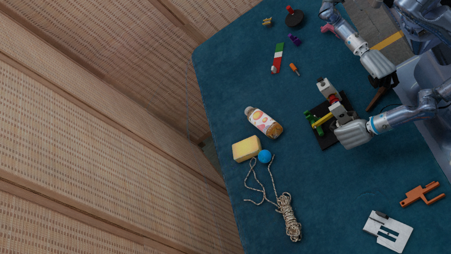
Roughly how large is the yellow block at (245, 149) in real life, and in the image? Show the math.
True span ≈ 11.5 cm
Edges: (233, 154), (260, 143)
Span in pixels = sqrt((260 - 233)^2 + (154 - 143)^2) = 29 px
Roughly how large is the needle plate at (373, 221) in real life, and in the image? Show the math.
True span ≈ 13.7 cm
Edges: (366, 221), (407, 241)
Span in pixels = sqrt((407 - 366)^2 + (241 - 221)^2) = 46 px
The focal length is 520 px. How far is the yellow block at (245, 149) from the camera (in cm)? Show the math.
Depth = focal length * true span / span in pixels = 520 * 11.5 / 29 = 206.2 cm
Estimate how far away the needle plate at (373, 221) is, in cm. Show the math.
Depth = focal length * true span / span in pixels = 520 * 13.7 / 46 = 154.9 cm
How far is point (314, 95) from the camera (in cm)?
193.8
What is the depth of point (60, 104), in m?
1.844
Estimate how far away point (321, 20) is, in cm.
208.8
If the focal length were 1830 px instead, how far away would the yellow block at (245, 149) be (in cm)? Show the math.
Depth = focal length * true span / span in pixels = 1830 * 11.5 / 29 = 725.7 cm
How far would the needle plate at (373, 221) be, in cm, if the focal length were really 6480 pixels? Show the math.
Depth = focal length * true span / span in pixels = 6480 * 13.7 / 46 = 1929.9 cm
